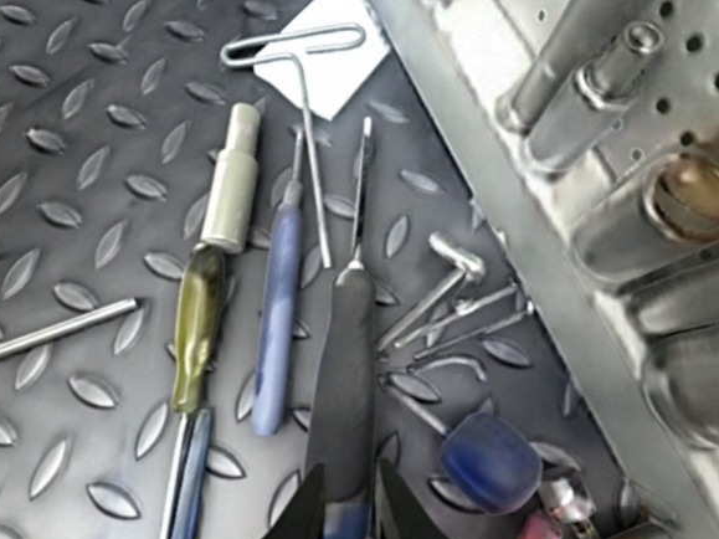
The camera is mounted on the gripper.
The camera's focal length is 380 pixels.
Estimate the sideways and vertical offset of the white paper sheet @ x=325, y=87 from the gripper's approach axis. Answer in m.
left by 0.015 and up by 0.123

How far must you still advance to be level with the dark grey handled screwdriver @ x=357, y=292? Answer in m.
0.073

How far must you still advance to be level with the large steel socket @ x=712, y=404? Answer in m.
0.016

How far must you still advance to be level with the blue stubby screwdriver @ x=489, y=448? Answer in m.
0.030

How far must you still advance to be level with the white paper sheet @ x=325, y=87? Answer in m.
0.160

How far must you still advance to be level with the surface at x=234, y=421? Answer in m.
0.059

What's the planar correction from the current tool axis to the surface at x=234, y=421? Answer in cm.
left by 5.2 and down by 2.6

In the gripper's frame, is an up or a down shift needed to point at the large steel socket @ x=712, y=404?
up

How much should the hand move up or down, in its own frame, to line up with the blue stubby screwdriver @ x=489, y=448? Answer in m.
down by 0.015

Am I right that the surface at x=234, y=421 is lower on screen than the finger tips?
no

